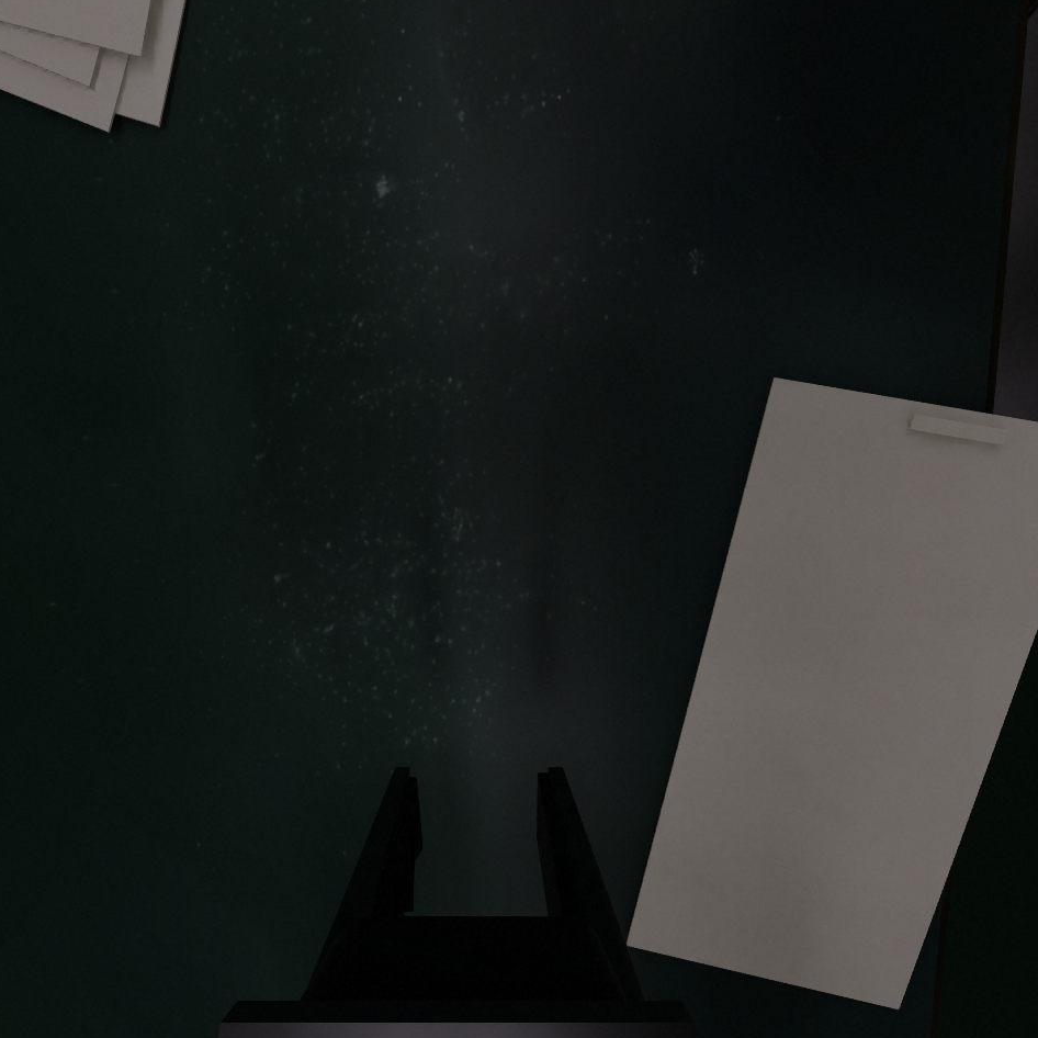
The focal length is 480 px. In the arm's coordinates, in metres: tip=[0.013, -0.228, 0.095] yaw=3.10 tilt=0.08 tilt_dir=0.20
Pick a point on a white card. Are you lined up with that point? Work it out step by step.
White card: pixel (899, 562)
Spot straight below the gripper: (491, 711)
Gap right in the image ~ 0.133 m
Gap up in the image ~ 0.059 m
Image right, in the arm's axes = (cos(yaw), sin(yaw)) = (cos(3.10), sin(3.10)) = (-0.999, 0.042)
Image up, in the arm's axes = (-sin(yaw), cos(yaw)) = (-0.042, -0.999)
Move = gap right * image right + gap up * image up = 0.133 * (-0.999, 0.042) + 0.059 * (-0.042, -0.999) = (-0.135, -0.053) m
Target = tip + move = (0.013, -0.228) + (-0.135, -0.053) = (-0.122, -0.281) m
Distance to move = sqrt((-0.135)**2 + (-0.053)**2) = 0.145 m
Lined up (within 0.02 m)? 0.145 >= 0.02, so no
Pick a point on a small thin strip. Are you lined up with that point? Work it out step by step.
Small thin strip: pixel (980, 433)
Spot straight below the gripper: (491, 711)
Gap right in the image ~ 0.150 m
Gap up in the image ~ 0.099 m
Image right, in the arm's axes = (cos(yaw), sin(yaw)) = (cos(3.10), sin(3.10)) = (-0.999, 0.042)
Image up, in the arm's axes = (-sin(yaw), cos(yaw)) = (-0.042, -0.999)
Move = gap right * image right + gap up * image up = 0.150 * (-0.999, 0.042) + 0.099 * (-0.042, -0.999) = (-0.154, -0.093) m
Target = tip + move = (0.013, -0.228) + (-0.154, -0.093) = (-0.141, -0.321) m
Distance to move = sqrt((-0.154)**2 + (-0.093)**2) = 0.180 m
Lined up (within 0.02 m)? 0.180 >= 0.02, so no
